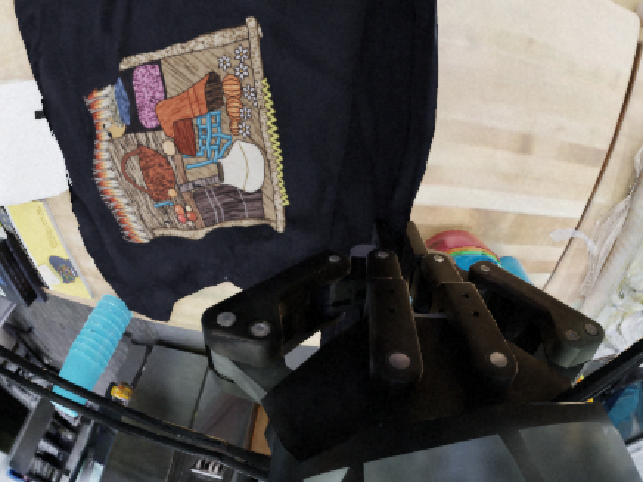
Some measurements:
how far away is the white cloth located at (15, 171) from point (413, 252)
Report lengths in mm. 557 mm.
In this picture, how far from the camera is point (263, 124)? Report lengths in mm. 310 mm.
what depth is the white cloth located at (15, 171) at
Report lengths in mm. 353 mm.
How far from point (621, 173) is point (633, 81)? Report lengths in mm. 129 mm.
checking depth order, point (413, 252) or point (151, 18) nearer the camera? Point (413, 252).
Can you tell if point (282, 369) is closer to the camera than point (633, 81)? Return a boolean. True
